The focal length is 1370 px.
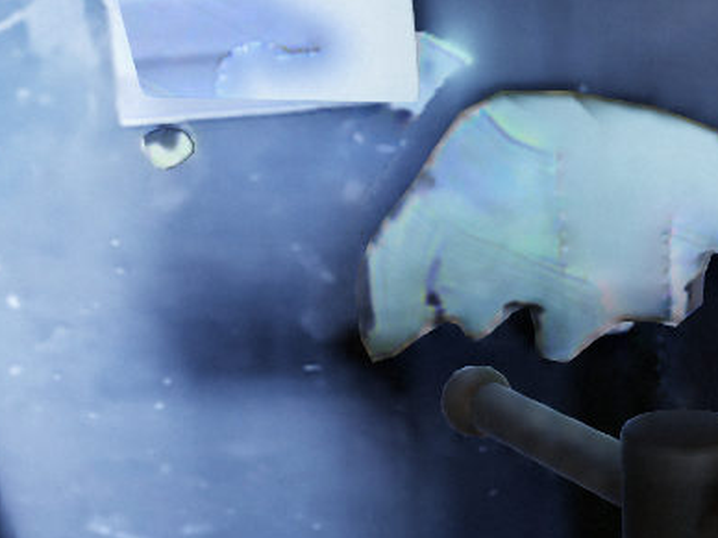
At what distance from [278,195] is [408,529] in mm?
56

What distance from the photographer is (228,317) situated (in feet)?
0.68

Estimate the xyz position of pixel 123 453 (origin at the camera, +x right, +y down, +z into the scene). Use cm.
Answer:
(-3.6, 2.8, 20.9)

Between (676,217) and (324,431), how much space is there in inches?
2.43

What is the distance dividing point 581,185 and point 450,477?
0.05 metres

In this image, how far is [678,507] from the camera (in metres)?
0.12

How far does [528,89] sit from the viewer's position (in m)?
0.20

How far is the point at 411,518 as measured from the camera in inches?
8.36

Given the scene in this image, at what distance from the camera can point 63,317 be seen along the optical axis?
0.20m

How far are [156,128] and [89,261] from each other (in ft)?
0.07

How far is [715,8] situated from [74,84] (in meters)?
0.09

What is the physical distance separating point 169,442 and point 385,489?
0.112 ft

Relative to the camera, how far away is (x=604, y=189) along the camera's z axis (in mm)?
191

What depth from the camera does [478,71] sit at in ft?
0.66

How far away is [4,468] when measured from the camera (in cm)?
20.9

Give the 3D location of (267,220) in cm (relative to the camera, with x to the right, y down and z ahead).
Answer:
(-1.4, -0.7, 20.3)

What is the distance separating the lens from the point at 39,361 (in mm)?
206

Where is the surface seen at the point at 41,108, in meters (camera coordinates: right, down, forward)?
(-0.046, -0.023, 0.199)
